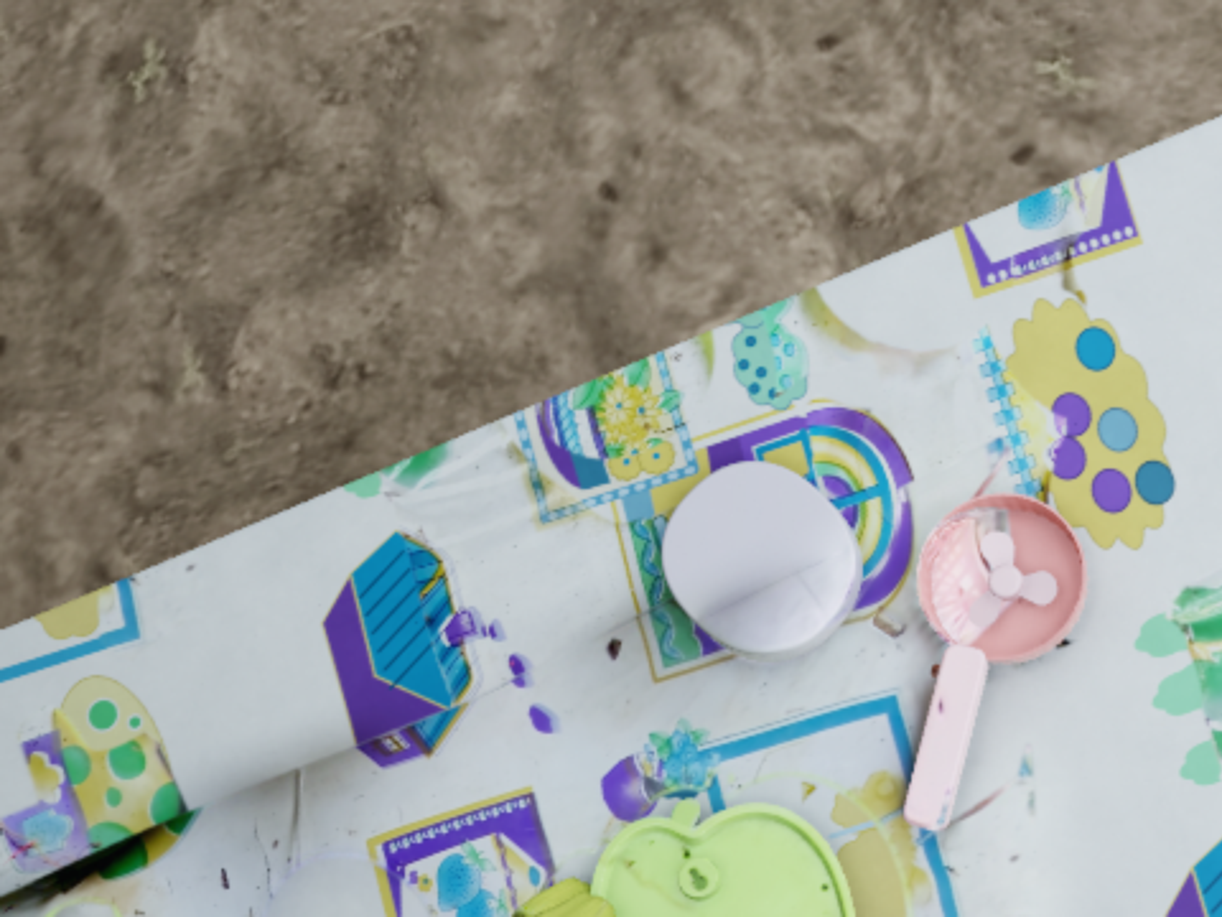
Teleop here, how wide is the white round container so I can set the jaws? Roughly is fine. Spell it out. thirteen centimetres
